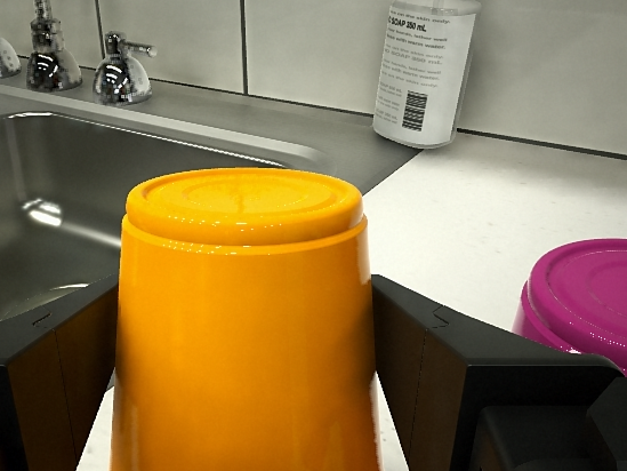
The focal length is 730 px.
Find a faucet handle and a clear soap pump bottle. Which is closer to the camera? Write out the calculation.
Faucet handle: at (123, 46), depth ≈ 70.6 cm
Clear soap pump bottle: at (416, 92), depth ≈ 57.1 cm
Comparison: 57.1 < 70.6
Closer to the camera: clear soap pump bottle
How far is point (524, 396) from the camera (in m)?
0.13
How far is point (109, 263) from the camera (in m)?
0.70
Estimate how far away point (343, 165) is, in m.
0.56
